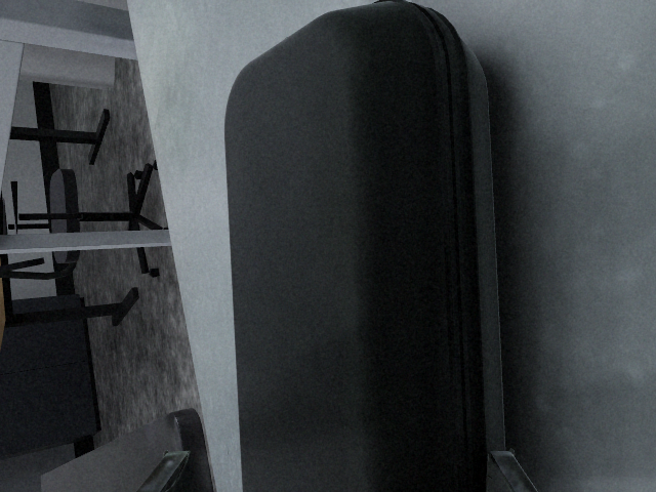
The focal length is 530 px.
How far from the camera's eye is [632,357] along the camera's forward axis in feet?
0.451

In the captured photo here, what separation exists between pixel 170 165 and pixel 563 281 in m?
0.351

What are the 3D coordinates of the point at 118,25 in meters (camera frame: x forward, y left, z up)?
(0.714, 0.276, 0.292)

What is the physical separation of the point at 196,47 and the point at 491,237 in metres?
0.291

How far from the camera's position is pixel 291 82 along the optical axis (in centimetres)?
16.5

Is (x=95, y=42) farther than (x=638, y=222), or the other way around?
(x=95, y=42)

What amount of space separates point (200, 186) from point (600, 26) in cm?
29.4

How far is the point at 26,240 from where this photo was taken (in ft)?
5.233

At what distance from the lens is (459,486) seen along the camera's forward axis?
0.145 metres

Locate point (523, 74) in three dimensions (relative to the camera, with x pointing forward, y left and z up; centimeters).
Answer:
(16.1, -6.0, 5.3)

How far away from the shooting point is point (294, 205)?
16.6cm

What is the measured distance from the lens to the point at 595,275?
0.145m

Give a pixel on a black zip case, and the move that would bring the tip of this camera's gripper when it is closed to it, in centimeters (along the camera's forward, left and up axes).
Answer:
(375,227), offset (-2.4, -0.9, 7.3)

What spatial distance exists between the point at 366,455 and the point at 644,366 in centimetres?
7.7

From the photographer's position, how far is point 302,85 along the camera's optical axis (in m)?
0.160

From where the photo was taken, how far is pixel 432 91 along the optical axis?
144 mm

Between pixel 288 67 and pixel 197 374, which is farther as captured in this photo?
pixel 197 374
